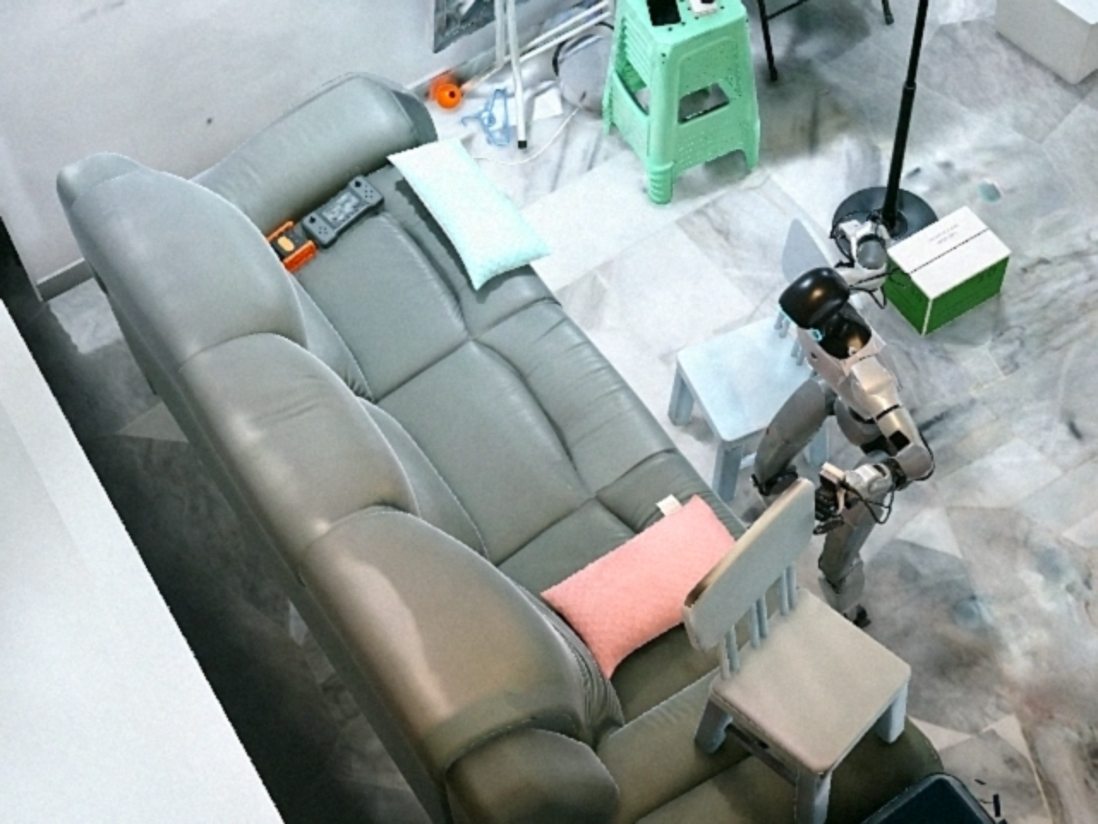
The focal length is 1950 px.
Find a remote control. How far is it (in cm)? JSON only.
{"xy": [330, 232], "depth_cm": 504.7}
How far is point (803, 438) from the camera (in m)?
4.54
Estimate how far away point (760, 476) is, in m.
4.69
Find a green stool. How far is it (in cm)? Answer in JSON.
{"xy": [699, 42], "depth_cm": 520.8}
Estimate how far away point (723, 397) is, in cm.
493.5
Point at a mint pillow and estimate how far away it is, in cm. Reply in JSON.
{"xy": [493, 218], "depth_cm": 496.6}
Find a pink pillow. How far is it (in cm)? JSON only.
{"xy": [632, 615], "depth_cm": 434.1}
